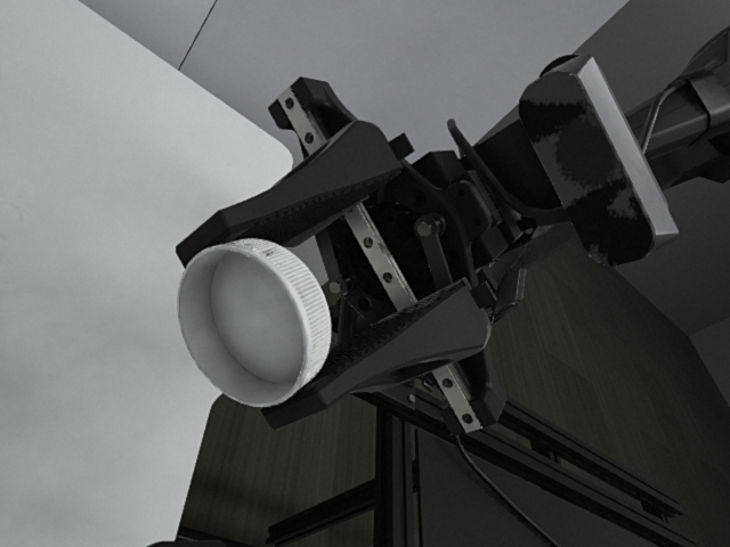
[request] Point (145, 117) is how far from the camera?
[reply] Roughly 0.546 m.
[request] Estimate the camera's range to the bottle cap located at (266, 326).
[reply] Roughly 0.120 m.
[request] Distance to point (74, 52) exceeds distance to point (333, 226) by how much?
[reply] Roughly 0.334 m.
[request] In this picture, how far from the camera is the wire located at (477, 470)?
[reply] Roughly 0.574 m.
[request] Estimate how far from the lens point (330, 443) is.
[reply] Roughly 1.418 m.
